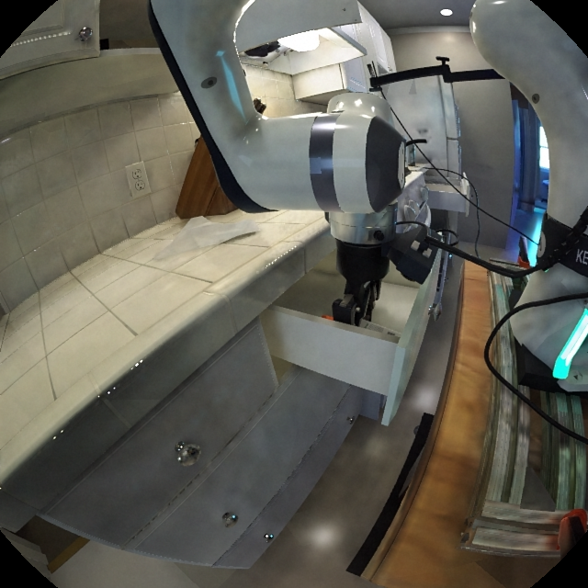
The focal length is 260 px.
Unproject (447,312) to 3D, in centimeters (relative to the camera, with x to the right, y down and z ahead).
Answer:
(103.6, 12.7, 153.7)

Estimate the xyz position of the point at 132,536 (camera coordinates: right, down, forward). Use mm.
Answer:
(-210, 316, 184)

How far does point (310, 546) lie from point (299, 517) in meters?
0.124

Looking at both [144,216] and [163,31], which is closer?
[163,31]

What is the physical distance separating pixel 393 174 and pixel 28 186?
81.5 centimetres

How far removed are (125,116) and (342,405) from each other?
3.653ft

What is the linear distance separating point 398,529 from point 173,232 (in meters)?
0.691

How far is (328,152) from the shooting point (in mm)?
173

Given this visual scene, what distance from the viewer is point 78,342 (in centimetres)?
23.0

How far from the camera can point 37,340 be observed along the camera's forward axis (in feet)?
0.808

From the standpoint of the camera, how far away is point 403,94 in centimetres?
136.8

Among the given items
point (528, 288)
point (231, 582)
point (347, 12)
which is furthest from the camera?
point (231, 582)

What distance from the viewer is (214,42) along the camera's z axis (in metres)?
0.112

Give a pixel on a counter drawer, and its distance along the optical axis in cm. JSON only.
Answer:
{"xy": [275, 424], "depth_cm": 41.2}

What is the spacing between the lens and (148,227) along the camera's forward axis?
0.734 meters

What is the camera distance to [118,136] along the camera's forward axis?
0.556 metres

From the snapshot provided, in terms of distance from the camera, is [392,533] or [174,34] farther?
[392,533]

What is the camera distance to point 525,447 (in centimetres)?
13.1
